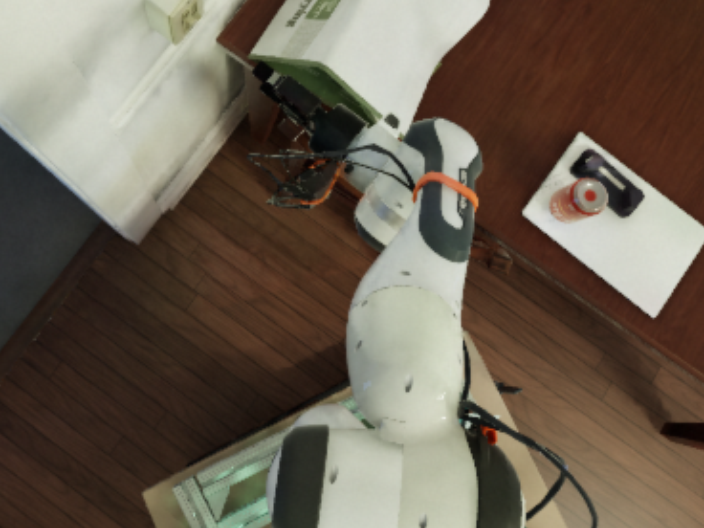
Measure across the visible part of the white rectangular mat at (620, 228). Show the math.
Real size ≈ 30.2 cm
Endpoints: (549, 173), (682, 276)
Size in pixels = √((682 − 549)² + (276 − 173)²) = 168 px
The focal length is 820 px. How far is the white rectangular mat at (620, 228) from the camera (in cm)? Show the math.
Distance from the camera = focal length × real size ÷ size in pixels = 820 × 30.2 ÷ 168 = 147.4 cm
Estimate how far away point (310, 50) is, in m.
1.40
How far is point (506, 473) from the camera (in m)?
0.67
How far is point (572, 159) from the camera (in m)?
1.52
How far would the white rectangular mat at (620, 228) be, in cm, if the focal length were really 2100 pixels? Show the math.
Distance from the camera = focal length × real size ÷ size in pixels = 2100 × 30.2 ÷ 168 = 377.5 cm
